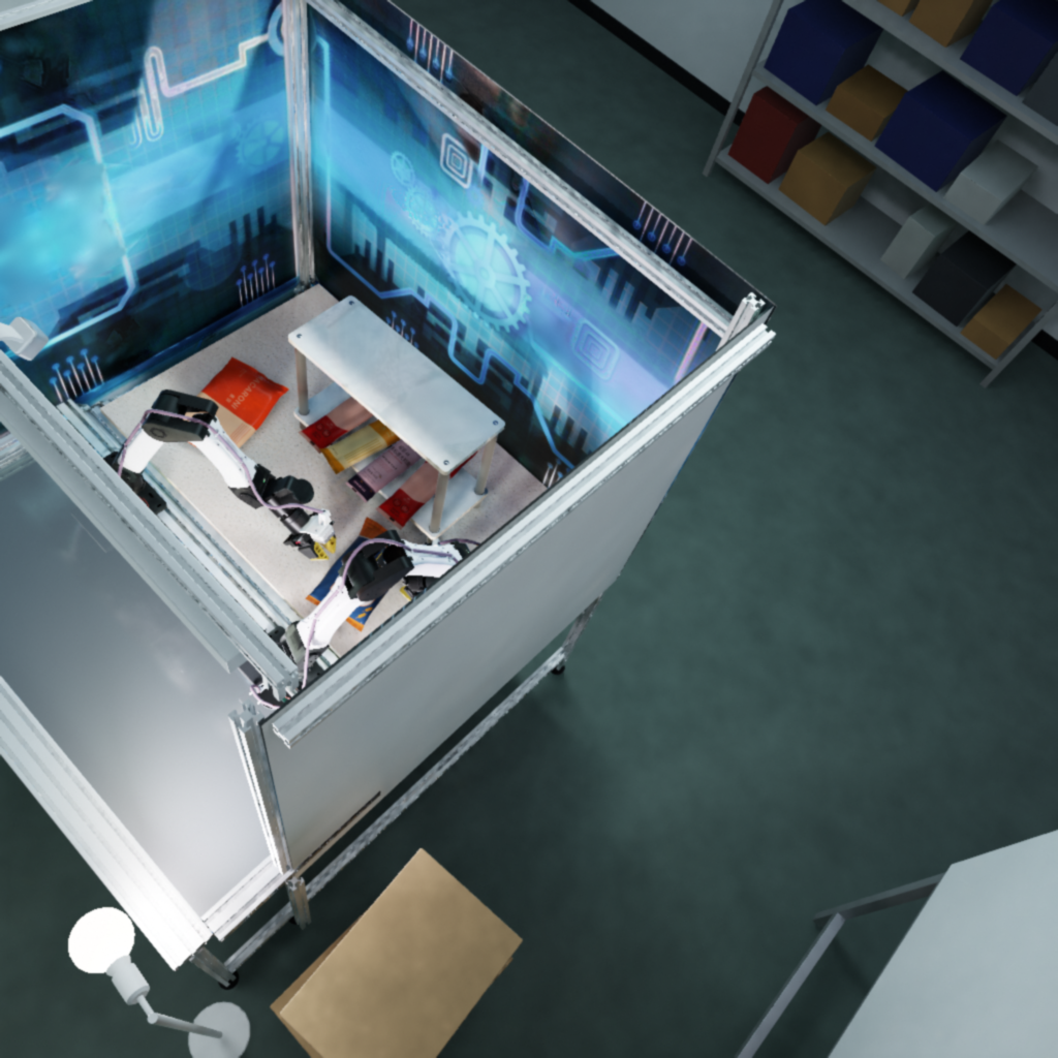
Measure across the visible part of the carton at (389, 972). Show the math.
Real span: about 28.5 cm
Edges: (346, 931), (454, 1034)
Apparent span = sqrt((454 - 346)^2 + (1034 - 931)^2) = 149 px
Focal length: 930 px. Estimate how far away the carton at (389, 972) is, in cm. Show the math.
Depth = focal length * real span / apparent span = 930 * 28.5 / 149 = 177.9 cm
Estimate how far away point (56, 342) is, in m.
2.148
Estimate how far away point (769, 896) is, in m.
2.769
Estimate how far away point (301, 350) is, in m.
2.086
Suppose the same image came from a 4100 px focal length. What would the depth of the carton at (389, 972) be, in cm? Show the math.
Depth = focal length * real span / apparent span = 4100 * 28.5 / 149 = 784.2 cm
